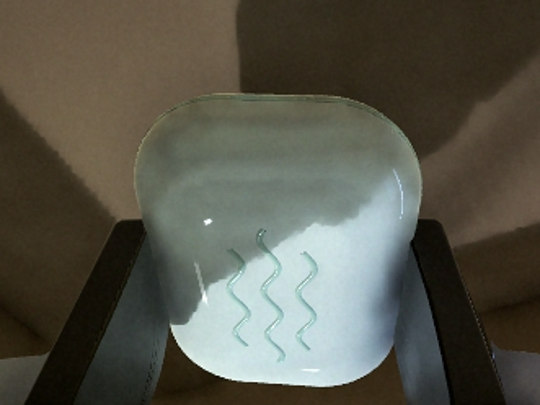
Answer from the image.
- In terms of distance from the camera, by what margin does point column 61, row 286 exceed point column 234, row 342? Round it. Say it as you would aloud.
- seven centimetres
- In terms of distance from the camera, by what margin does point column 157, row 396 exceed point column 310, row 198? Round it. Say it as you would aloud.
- twelve centimetres
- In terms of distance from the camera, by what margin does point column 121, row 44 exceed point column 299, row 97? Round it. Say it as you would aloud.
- four centimetres
